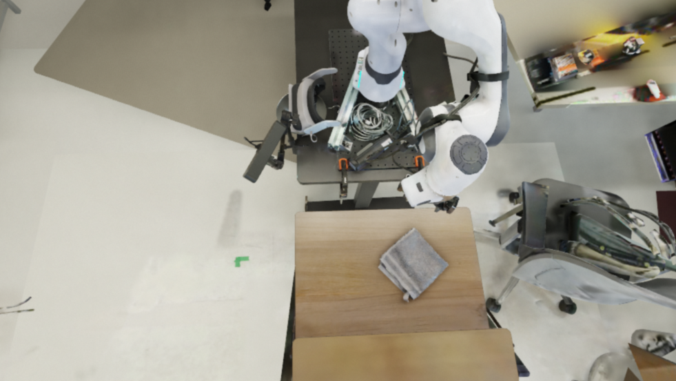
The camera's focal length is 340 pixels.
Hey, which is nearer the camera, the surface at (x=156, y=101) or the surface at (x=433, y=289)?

The surface at (x=433, y=289).

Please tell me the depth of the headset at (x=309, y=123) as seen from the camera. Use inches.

43.5 inches.

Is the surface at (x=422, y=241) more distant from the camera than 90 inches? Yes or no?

No.

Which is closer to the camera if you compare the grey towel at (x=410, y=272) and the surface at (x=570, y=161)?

The grey towel at (x=410, y=272).

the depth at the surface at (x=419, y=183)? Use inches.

29.4 inches.

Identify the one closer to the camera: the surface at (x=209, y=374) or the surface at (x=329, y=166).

The surface at (x=329, y=166).

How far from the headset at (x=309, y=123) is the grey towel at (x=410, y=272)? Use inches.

23.2 inches.

